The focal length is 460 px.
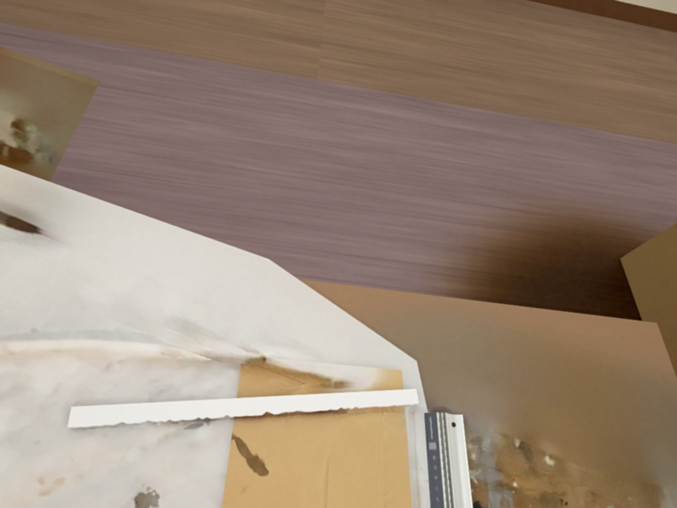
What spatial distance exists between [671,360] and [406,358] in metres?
1.314

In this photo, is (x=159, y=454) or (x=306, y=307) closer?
(x=159, y=454)

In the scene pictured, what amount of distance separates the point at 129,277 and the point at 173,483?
22.9 cm

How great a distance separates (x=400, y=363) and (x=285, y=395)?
0.452 feet

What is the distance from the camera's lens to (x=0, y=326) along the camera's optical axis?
47.8 cm

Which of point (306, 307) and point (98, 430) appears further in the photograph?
point (306, 307)

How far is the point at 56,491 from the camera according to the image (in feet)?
1.359

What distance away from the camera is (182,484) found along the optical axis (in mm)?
434

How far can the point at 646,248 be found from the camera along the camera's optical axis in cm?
157.4

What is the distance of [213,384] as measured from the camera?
19.15 inches

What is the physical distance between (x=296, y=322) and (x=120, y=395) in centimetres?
19.7

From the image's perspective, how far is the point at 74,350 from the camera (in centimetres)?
47.4

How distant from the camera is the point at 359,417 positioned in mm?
493

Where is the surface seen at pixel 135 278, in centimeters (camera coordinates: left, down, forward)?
(23.4, 2.9, 53.2)

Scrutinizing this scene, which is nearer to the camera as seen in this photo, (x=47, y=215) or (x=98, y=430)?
(x=98, y=430)

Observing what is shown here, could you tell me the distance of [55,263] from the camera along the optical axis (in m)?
0.524

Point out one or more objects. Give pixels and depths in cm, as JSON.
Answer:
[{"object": "white strip", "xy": [385, 399], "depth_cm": 50.4}]

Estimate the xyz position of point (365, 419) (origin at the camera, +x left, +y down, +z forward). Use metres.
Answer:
(-0.029, 0.177, 0.493)
